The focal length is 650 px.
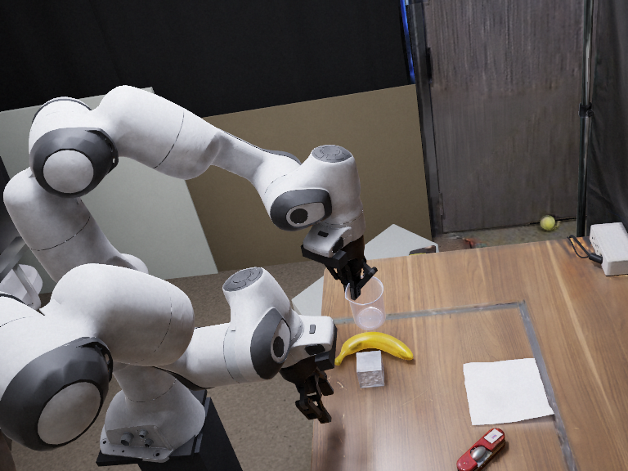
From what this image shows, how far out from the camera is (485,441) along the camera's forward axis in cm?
118.4

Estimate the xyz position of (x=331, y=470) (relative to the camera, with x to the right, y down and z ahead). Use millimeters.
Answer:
(33, 442, 1228)

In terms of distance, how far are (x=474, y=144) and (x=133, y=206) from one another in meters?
1.554

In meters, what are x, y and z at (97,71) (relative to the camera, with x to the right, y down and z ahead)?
(-0.873, -0.662, 2.640)

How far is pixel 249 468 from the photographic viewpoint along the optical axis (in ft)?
7.527

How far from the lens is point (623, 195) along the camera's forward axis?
151.7 centimetres

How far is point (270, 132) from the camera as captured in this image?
9.017ft

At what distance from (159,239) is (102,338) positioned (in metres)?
2.461

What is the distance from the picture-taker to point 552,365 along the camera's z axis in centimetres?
132.3

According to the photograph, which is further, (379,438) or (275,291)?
(379,438)

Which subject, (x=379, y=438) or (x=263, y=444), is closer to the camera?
(x=379, y=438)

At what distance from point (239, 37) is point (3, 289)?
4.489 feet

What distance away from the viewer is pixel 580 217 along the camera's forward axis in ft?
5.711

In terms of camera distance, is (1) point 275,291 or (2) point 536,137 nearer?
(1) point 275,291

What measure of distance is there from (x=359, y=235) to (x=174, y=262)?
2.105 metres

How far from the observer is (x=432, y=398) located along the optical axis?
1315 mm

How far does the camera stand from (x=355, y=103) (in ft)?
8.696
